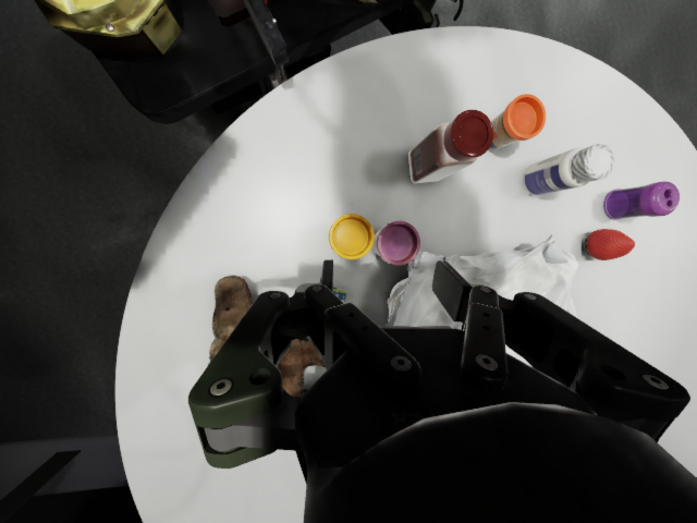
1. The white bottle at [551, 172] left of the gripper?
nope
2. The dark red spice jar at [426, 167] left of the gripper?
nope
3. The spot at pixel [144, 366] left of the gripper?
yep
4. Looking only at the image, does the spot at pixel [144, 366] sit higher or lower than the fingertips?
lower
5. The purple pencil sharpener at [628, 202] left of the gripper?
nope
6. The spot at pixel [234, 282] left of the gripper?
yep
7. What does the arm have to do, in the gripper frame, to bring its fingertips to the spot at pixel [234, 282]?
left: 14.5 cm / down: 5.9 cm / forward: 9.8 cm
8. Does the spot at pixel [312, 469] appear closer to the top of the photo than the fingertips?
nope
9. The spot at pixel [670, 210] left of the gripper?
nope
